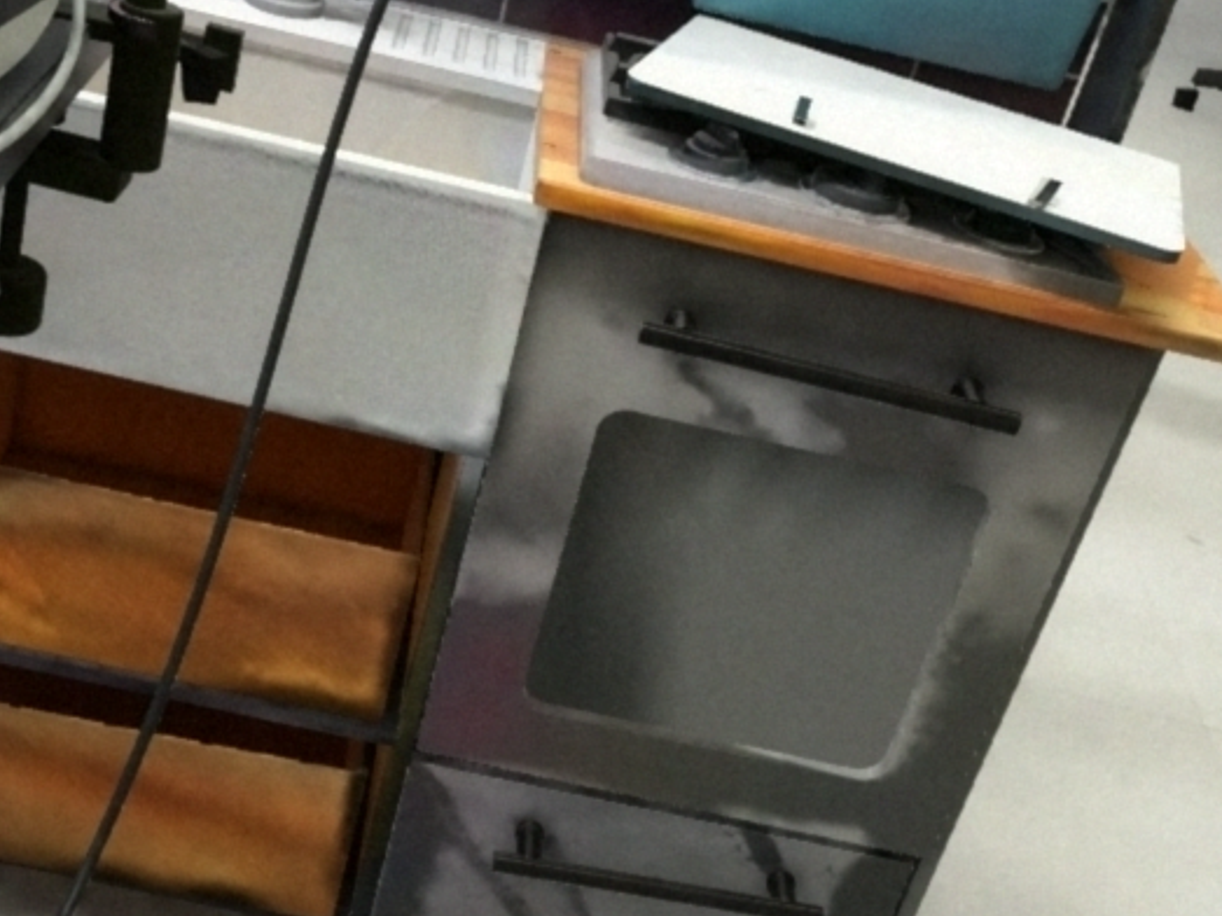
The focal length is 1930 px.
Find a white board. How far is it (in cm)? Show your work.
Pixel: (809, 94)
Edge pixels: (654, 51), (1181, 217)
Size in pixels = √((1181 − 654)² + (217 − 51)²) = 553 px
True size ≈ 29.7 cm
Distance from the camera = focal length × true size / size in pixels = 1930 × 29.7 / 553 = 103.7 cm
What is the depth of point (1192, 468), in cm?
240.3
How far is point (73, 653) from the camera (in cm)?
115.9
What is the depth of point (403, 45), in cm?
114.6
